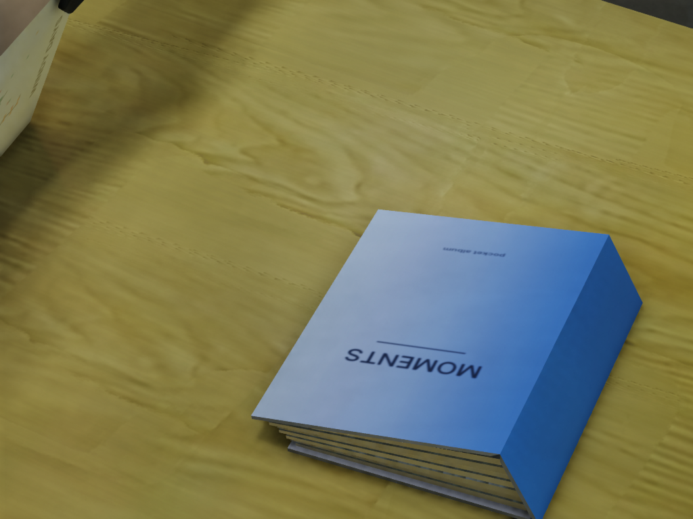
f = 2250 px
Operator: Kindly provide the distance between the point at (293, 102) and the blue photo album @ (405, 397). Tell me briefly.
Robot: My estimate is 25.6 cm.
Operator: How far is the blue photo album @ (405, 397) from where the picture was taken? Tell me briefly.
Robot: Approximately 99.2 cm.
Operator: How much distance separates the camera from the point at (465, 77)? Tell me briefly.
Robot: Looks like 120.9 cm.
